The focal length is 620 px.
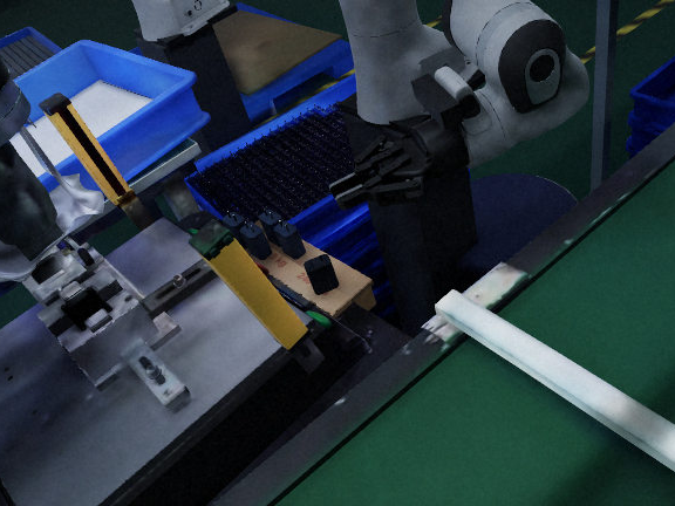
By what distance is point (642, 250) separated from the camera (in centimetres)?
71.9

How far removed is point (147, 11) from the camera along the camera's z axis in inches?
57.25

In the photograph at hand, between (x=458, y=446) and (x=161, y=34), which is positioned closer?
(x=458, y=446)

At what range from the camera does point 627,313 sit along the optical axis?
66.1 centimetres

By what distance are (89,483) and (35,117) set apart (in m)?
0.88

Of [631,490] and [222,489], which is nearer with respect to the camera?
[631,490]

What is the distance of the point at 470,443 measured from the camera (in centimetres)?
60.2

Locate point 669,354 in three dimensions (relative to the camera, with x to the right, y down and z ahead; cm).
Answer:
(33.9, 10.3, 61.3)

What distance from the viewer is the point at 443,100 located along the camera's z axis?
72.2cm

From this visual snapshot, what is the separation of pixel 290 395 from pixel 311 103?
1104 mm

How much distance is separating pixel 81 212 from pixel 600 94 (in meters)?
1.38

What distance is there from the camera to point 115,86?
1.31 meters

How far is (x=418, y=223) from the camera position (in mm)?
1088

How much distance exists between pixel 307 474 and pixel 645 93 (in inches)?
60.48

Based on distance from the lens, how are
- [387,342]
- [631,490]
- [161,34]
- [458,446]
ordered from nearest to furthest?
[631,490], [458,446], [387,342], [161,34]

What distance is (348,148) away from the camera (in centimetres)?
150.4

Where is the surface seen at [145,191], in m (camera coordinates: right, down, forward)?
(-0.323, -0.104, 1.079)

